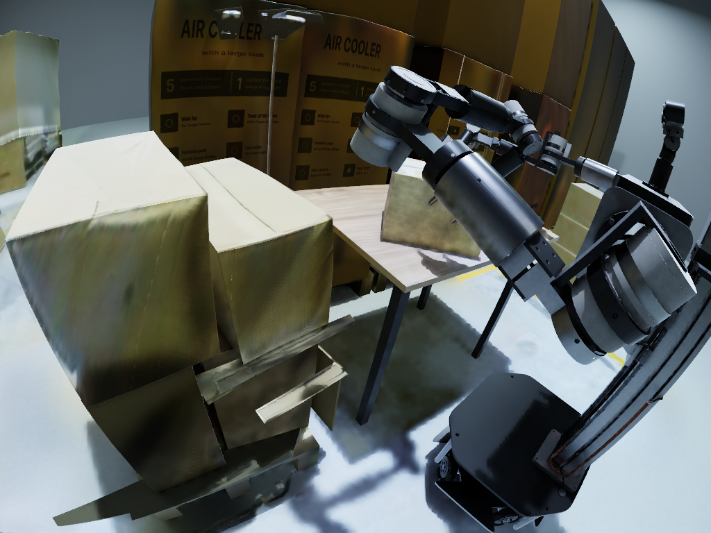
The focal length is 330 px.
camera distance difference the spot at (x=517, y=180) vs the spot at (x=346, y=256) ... 0.72 m
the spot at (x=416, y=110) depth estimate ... 0.43 m
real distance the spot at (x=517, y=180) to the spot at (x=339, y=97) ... 1.83 m
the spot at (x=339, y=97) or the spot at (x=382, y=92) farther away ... the spot at (x=339, y=97)
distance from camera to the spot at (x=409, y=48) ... 1.21 m
